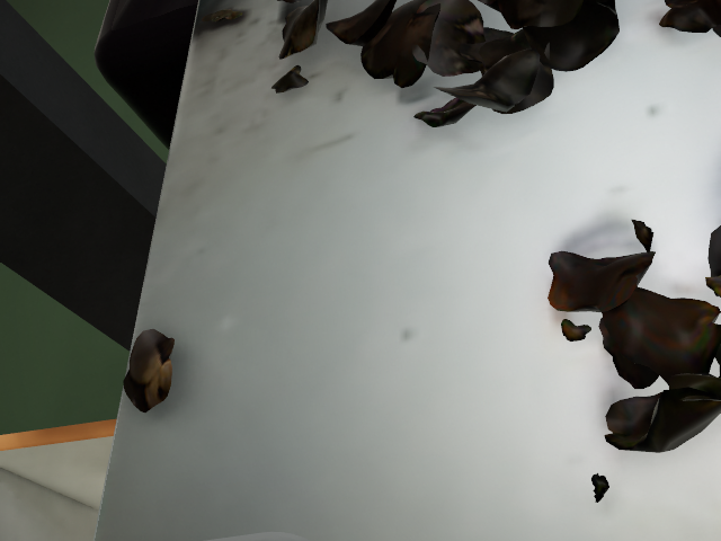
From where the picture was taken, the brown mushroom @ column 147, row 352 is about 14.5in away.
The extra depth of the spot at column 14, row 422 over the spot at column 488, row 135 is 45.5in.
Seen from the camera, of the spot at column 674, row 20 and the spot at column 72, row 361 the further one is the spot at column 72, row 361.
